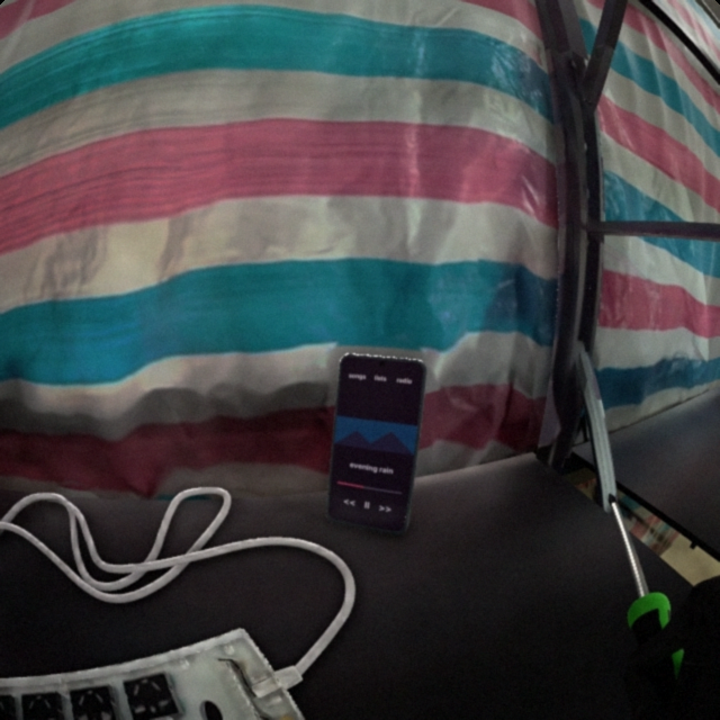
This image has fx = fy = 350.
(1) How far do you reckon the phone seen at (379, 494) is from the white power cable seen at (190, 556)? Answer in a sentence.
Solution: The Euclidean distance from the phone seen at (379, 494) to the white power cable seen at (190, 556) measures 0.169 meters.
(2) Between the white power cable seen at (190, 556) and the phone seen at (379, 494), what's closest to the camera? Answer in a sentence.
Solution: The nearer to the camera, of the white power cable seen at (190, 556) and the phone seen at (379, 494), is the white power cable.
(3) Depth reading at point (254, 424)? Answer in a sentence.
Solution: The depth at point (254, 424) is 0.316 meters.
